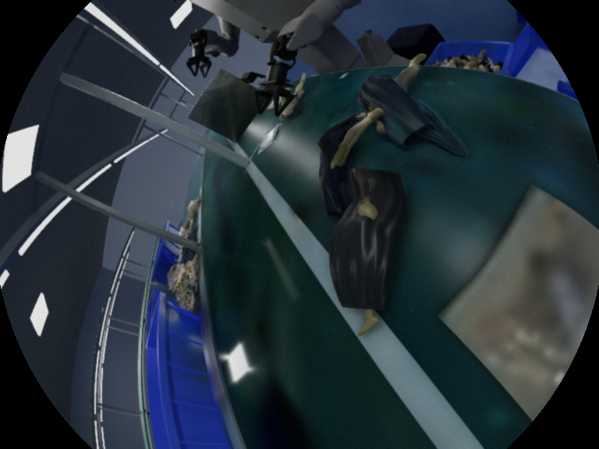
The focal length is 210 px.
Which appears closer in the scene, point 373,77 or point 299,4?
point 373,77

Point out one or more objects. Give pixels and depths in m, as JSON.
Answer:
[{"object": "dark box", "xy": [222, 98], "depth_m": 0.903}, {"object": "doll", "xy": [343, 135], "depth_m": 0.320}]

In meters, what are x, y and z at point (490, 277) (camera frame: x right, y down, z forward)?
(0.178, 0.050, 0.134)

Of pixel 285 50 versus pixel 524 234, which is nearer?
pixel 524 234

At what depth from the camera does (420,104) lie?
246mm

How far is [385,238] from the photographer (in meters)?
0.208

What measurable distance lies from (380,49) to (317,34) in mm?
533

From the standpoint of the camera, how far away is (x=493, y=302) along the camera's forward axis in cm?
12.4

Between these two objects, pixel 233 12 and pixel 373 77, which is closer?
pixel 373 77

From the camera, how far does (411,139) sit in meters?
0.256

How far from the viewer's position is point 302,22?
411 mm

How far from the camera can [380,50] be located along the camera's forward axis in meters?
0.744

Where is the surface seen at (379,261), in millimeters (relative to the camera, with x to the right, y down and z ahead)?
(81, 38, 201)

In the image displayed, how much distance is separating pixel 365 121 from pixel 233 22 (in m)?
0.827

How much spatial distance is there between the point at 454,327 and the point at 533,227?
12.5 cm

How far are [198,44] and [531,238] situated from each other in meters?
1.220

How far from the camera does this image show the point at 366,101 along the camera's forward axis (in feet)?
0.972

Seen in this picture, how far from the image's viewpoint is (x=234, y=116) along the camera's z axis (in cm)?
98.1
